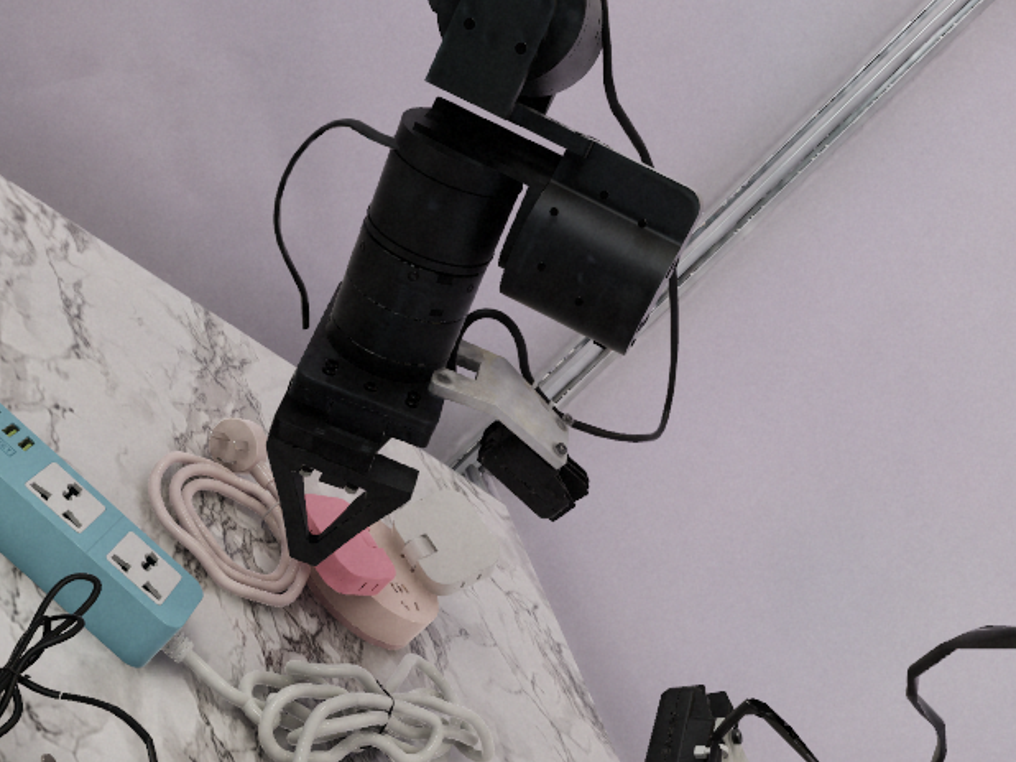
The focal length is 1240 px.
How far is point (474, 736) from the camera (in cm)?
71.5
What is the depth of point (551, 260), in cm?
48.7
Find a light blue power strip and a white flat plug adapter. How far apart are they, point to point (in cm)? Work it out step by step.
Light blue power strip: at (71, 515), depth ≈ 57.9 cm
White flat plug adapter: at (436, 543), depth ≈ 81.2 cm
Offset across the image ≈ 18.7 cm
Depth offset = 81.2 - 57.9 = 23.3 cm
Straight-line distance = sqrt(offset across the image^2 + depth offset^2) = sqrt(18.7^2 + 23.3^2) = 29.9 cm
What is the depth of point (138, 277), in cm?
91.8
